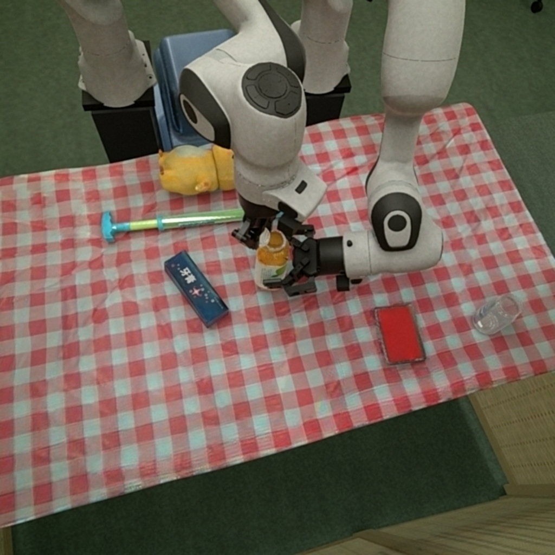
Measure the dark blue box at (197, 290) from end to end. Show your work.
Real size ≈ 16.6 cm
Endpoints: (172, 256), (219, 320)
Size in the image = √((219 - 172)² + (320 - 256)²) = 79 px
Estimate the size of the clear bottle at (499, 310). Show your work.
Real size ≈ 11.1 cm
Endpoints: (476, 327), (519, 298)
Size in the image = √((519 - 476)² + (327 - 298)²) = 52 px
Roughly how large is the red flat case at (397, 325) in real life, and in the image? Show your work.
Real size ≈ 12.3 cm
Endpoints: (393, 305), (407, 363)
Size in the image = √((407 - 393)² + (363 - 305)²) = 60 px
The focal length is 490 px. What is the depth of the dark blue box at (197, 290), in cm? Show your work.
Depth = focal length · real size / size in the image = 490 · 16.6 / 79 = 103.0 cm
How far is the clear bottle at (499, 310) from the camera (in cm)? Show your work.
Depth = focal length · real size / size in the image = 490 · 11.1 / 52 = 104.6 cm
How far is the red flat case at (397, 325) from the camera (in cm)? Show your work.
Depth = focal length · real size / size in the image = 490 · 12.3 / 60 = 100.5 cm
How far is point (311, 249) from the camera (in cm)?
95.8
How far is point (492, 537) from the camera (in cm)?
99.1
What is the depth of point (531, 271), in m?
1.106
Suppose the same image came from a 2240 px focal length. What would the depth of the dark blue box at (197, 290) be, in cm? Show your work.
Depth = focal length · real size / size in the image = 2240 · 16.6 / 79 = 470.7 cm
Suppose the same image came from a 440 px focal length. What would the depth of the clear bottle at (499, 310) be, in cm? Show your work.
Depth = focal length · real size / size in the image = 440 · 11.1 / 52 = 93.9 cm
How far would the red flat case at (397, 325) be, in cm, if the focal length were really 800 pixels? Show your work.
Depth = focal length · real size / size in the image = 800 · 12.3 / 60 = 164.0 cm
